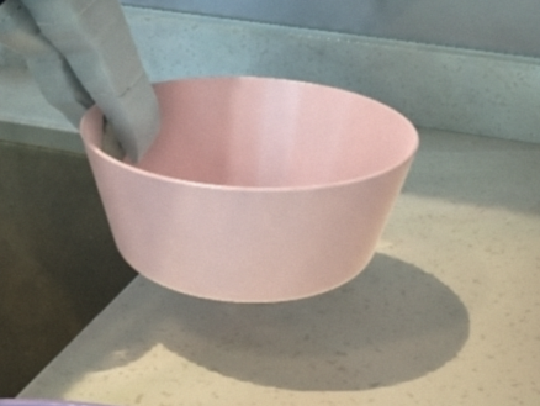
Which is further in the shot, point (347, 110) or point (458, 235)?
point (458, 235)

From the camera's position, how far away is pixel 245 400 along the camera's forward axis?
15.42 inches

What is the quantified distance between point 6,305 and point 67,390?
0.302 m

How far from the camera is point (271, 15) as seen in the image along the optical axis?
2.247ft

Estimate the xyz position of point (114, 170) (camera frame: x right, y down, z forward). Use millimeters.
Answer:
(-50, -10, 381)

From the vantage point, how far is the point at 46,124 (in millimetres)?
636

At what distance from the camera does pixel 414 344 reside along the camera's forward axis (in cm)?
43.3

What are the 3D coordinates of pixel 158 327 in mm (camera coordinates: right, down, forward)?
(-41, 45, 434)

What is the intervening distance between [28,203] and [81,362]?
0.861 ft

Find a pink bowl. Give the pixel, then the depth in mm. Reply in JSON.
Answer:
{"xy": [239, 214], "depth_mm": 368}

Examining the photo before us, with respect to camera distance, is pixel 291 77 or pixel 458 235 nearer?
pixel 458 235

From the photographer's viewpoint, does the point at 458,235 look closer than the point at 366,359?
No

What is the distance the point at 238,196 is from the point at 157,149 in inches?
4.00

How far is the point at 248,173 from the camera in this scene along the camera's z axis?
474 mm

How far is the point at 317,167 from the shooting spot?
46.6 cm

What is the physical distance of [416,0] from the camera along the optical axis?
65.6 centimetres

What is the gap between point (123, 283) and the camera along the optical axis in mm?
652

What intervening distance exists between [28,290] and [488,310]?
306 mm
